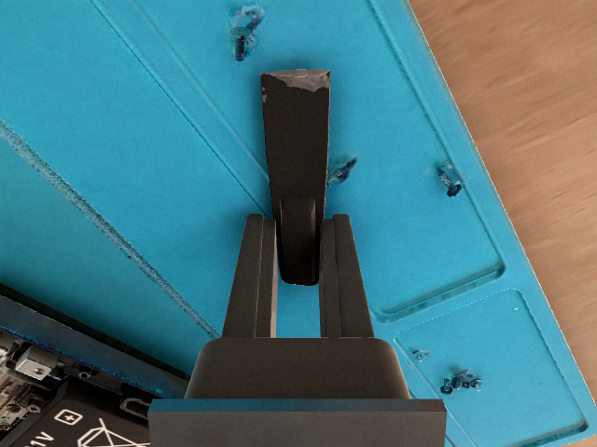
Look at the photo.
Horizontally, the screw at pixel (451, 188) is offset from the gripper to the right.
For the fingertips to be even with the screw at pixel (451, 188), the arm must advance 0.005 metres.
